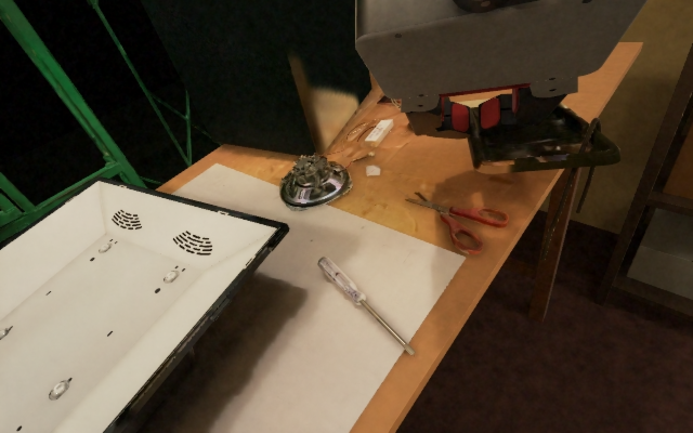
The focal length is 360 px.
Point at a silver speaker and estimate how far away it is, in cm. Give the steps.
Pixel: (335, 183)
Edges: (279, 190), (348, 172)
Size in the image = sqrt((348 - 279)**2 + (190 - 172)**2) = 71 px
True size ~ 12.0 cm
Depth = focal length * true size / size in the image = 360 * 12.0 / 71 = 60.8 cm
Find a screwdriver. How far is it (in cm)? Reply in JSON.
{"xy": [343, 279], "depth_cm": 42.1}
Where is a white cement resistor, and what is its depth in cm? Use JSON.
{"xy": [375, 142], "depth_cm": 65.2}
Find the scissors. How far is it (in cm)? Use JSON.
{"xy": [470, 212], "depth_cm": 47.3}
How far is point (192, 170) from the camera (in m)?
0.748
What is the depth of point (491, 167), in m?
0.429
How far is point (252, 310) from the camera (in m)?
0.440
